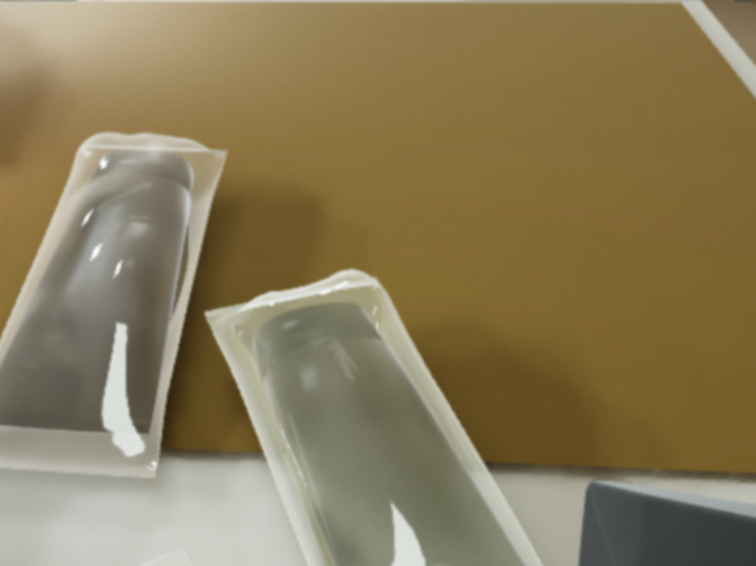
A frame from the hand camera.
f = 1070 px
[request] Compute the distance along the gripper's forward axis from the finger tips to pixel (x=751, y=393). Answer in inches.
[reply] About 7.8 in.
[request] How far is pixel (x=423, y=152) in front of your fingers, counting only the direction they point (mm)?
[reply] Approximately 337 mm.
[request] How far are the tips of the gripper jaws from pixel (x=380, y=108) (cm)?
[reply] 38.0 cm in a straight line.
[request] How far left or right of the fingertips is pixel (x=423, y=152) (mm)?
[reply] 79 mm to the right, approximately.
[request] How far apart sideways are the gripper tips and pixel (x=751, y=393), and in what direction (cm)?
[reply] Best guess: 16.0 cm to the right.
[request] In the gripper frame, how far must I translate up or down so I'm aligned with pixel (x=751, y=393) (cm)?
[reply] It's 5.8 cm down in the gripper's frame.
